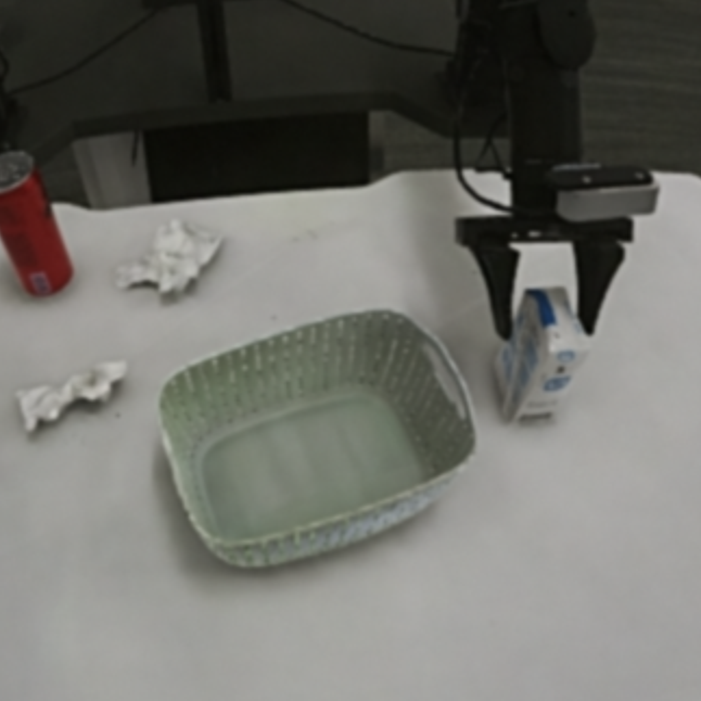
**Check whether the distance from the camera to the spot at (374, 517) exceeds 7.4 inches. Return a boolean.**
true

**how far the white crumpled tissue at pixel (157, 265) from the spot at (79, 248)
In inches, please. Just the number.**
4.3

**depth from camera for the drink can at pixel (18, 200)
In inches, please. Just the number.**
21.3

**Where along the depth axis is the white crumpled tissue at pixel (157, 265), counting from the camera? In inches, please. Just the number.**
25.4

